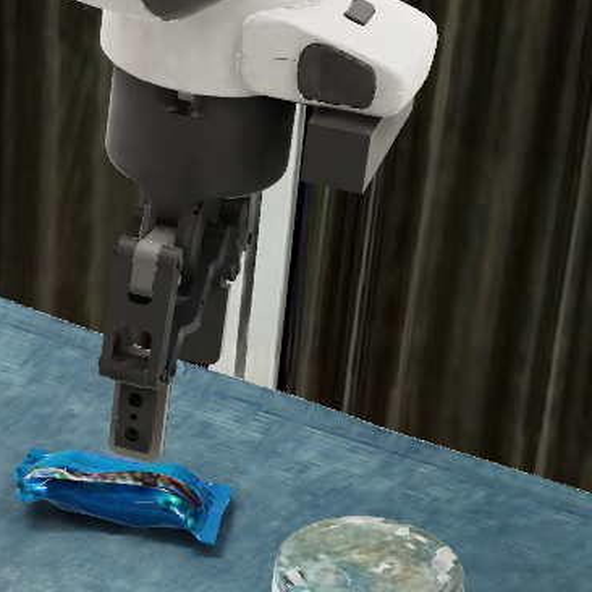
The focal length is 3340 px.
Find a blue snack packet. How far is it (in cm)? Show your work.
Position in the image: (135, 489)
Opposite edges: (19, 464), (222, 511)
Size in the image = sqrt((222 - 19)^2 + (511 - 464)^2) = 208 px
Real size ≈ 11.7 cm
Depth = focal length * real size / size in the image = 3340 * 11.7 / 208 = 187.9 cm
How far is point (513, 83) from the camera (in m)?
1.967
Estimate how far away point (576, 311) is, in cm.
200.5
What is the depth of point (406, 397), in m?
2.087
